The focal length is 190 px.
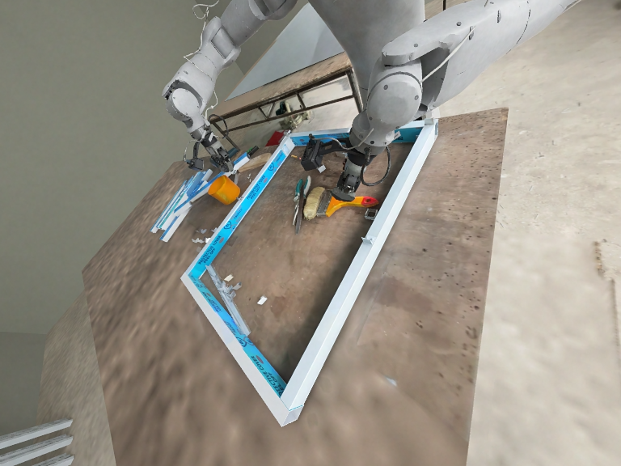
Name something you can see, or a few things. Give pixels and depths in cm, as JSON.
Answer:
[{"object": "orange paint brush", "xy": [327, 206], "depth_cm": 57.2}, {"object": "pale blue sheet", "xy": [319, 43], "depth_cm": 156.6}, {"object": "turquoise filmed tube", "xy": [170, 218], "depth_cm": 108.4}, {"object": "long angle strip", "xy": [237, 318], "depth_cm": 54.9}, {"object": "orange cup", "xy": [224, 191], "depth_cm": 85.8}]

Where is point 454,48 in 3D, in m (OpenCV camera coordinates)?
(0.190, -0.242, 0.248)

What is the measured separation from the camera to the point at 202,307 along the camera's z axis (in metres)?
0.564

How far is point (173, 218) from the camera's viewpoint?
1.097 meters

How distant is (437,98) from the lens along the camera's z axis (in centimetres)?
29.8

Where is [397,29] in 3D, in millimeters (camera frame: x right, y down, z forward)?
(229, -536, 496)

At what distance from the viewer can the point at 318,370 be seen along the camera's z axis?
37.6 centimetres

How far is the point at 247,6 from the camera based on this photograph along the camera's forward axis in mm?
577

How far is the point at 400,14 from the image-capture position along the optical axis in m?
0.470

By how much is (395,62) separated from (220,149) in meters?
0.656

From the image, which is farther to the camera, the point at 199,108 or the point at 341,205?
the point at 199,108

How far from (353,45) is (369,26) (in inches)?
2.55

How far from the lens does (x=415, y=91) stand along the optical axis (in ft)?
0.809

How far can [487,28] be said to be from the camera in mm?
246

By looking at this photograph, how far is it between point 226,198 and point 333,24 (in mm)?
716

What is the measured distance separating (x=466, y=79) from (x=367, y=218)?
306mm

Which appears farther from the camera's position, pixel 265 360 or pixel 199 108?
pixel 199 108

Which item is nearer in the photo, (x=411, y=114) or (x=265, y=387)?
(x=411, y=114)
